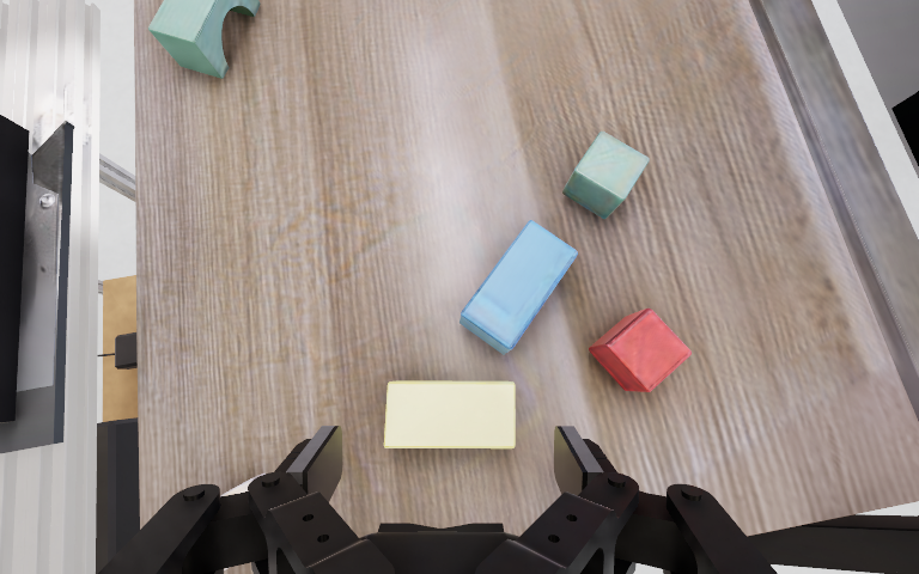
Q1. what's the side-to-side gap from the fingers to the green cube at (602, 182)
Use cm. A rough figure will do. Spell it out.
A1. Eight centimetres to the right

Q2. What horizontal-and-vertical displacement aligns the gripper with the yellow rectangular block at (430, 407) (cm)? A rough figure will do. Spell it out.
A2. One centimetre to the left, then one centimetre up

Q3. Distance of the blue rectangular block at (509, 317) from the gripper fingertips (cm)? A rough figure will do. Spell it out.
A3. Six centimetres

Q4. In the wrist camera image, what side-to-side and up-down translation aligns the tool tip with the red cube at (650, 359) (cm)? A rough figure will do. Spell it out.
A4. Nine centimetres to the right, then three centimetres up

